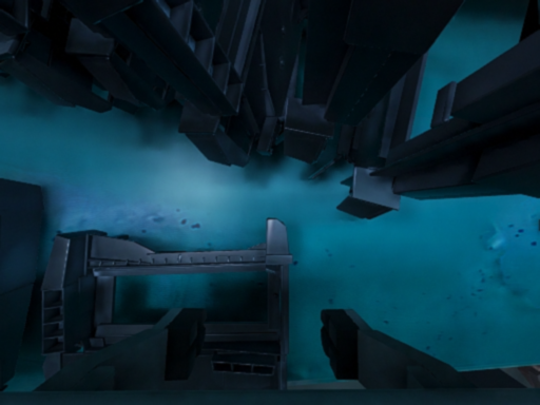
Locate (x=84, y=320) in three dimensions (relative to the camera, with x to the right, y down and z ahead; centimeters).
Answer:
(-13.8, 8.7, 12.4)

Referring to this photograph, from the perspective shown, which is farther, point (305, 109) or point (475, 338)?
point (475, 338)

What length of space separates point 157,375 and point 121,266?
10.1 centimetres

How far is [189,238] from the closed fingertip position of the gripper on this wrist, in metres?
0.120

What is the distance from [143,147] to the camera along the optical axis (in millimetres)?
166

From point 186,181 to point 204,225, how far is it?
47 millimetres

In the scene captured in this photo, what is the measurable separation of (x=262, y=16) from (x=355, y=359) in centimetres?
18.0

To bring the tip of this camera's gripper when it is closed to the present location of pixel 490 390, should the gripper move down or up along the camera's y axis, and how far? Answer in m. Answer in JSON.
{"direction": "up", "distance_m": 0.020}

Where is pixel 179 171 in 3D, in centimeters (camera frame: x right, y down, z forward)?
(-9.1, -3.1, 16.9)

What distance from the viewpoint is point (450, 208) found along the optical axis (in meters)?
0.195

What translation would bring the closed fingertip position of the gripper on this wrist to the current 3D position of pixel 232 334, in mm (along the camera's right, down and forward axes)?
(-26, 46, 50)

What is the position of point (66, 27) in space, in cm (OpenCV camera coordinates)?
(-11.3, -9.7, 9.3)

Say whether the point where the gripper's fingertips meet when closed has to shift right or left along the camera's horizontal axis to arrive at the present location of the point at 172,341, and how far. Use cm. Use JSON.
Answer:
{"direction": "left", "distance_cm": 3.3}

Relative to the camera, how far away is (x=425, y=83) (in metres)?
0.193

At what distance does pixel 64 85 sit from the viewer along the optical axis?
0.094 metres

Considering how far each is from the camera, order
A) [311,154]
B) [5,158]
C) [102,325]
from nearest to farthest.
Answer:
[311,154] < [102,325] < [5,158]

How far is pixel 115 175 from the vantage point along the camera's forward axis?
0.537 feet

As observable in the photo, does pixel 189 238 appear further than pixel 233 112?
Yes

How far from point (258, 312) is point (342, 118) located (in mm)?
189

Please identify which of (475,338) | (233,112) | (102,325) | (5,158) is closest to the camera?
(233,112)

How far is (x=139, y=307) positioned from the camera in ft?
0.542

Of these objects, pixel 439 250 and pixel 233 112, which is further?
pixel 439 250

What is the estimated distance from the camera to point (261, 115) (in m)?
0.125

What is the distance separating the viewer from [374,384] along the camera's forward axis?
57mm

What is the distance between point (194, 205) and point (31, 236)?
13.8cm

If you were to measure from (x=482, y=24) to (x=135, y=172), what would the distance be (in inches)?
16.90

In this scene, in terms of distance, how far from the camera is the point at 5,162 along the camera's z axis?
15.5 centimetres
